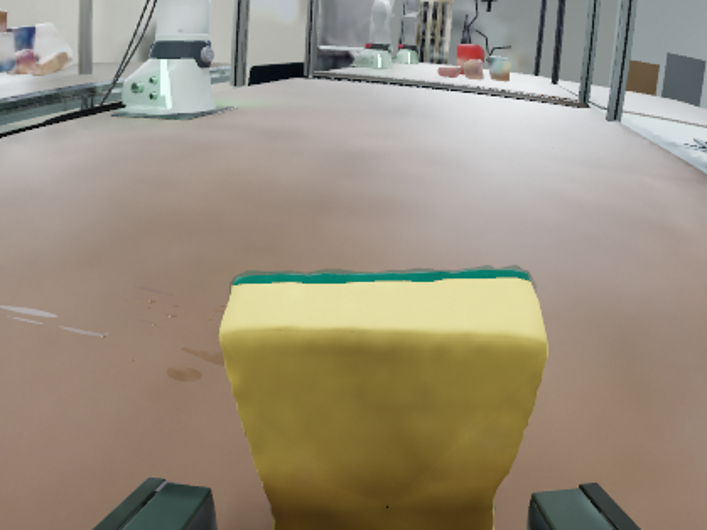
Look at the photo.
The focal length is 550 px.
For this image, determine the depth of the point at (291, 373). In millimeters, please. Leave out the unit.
107
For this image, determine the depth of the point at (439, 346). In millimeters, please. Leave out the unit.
103
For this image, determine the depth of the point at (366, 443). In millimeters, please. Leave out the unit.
115
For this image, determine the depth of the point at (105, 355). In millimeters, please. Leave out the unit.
259
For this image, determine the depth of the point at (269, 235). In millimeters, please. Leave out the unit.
430
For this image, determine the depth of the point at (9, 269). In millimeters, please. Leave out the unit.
338
